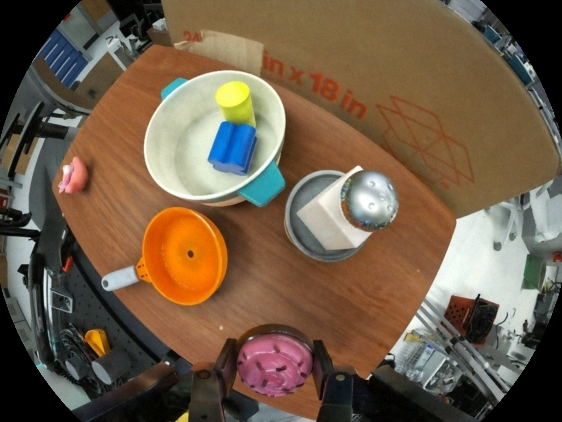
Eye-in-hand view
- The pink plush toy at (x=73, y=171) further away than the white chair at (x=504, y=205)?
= No.
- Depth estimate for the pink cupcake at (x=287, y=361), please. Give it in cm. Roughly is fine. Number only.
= 8
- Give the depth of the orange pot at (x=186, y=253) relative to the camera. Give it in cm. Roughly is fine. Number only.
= 18
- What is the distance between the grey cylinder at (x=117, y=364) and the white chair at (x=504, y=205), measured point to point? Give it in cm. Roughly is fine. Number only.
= 209
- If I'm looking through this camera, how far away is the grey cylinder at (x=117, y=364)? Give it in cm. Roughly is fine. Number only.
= 16
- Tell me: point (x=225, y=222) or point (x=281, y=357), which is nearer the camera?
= point (x=281, y=357)
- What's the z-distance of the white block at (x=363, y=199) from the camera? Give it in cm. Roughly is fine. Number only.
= 7
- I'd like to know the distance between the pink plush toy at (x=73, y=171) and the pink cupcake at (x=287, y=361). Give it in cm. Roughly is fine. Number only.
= 34
